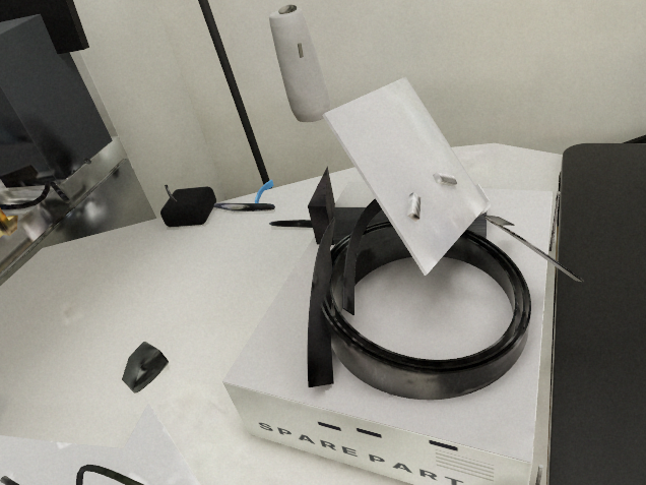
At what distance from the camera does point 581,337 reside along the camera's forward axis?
59.2cm

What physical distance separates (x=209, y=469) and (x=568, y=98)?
5.475 feet

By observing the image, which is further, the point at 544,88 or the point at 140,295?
the point at 544,88

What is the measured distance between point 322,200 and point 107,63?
1.224m

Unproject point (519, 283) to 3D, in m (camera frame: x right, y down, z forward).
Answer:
(0.216, 0.045, 0.525)

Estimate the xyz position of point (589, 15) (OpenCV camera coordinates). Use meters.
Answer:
(0.837, -0.711, 1.497)

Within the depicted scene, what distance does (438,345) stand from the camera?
0.515m

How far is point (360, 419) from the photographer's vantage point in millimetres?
465

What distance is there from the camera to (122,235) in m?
1.033

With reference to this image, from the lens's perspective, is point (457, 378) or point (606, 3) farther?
point (606, 3)

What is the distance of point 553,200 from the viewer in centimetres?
85.1

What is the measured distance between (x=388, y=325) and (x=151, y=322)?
17.20 inches

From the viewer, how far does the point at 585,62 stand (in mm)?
1582

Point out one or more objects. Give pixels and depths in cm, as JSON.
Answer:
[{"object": "black coiled strap", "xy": [328, 293], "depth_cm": 52.4}, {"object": "white board", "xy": [382, 121], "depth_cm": 56.6}]

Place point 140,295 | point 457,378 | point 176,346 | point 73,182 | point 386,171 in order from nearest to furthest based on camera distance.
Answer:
1. point 457,378
2. point 386,171
3. point 176,346
4. point 140,295
5. point 73,182

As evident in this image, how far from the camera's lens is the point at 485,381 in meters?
0.459

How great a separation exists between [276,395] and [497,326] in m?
0.249

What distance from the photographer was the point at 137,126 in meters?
1.668
